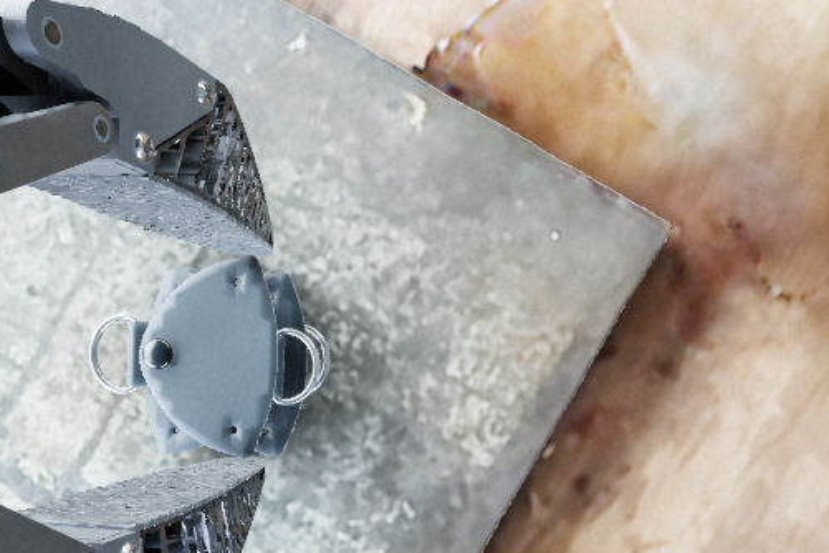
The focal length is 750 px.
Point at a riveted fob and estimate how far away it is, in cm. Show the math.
Pixel: (214, 322)
Edges: (164, 409), (252, 255)
Size in the image = √((252 - 164)² + (409 - 255)²) = 177 px
Real size ≈ 4.7 cm
Distance = focal length × real size / size in the image = 750 × 4.7 / 177 = 19.9 cm
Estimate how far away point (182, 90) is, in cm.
13.8
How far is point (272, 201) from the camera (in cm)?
22.6
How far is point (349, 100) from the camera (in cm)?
22.5
